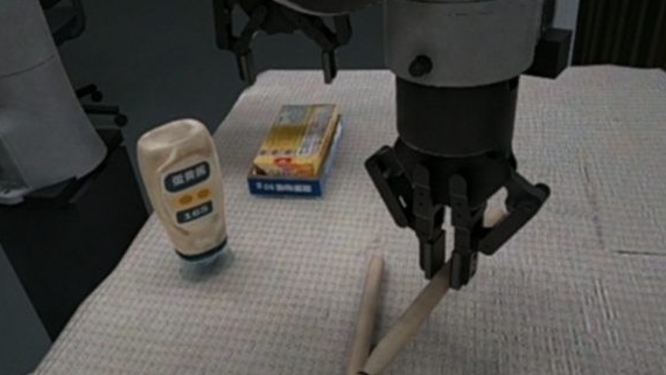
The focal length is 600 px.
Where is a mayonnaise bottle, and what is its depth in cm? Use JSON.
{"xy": [166, 164], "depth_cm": 50.3}
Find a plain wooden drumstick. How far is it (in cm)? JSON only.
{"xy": [360, 351], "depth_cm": 47.0}
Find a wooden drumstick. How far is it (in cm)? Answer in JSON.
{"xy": [386, 351], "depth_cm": 40.1}
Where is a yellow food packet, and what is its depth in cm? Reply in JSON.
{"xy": [284, 141], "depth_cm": 70.4}
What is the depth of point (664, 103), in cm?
76.4
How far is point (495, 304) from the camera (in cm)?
51.6
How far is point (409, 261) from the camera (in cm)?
57.4
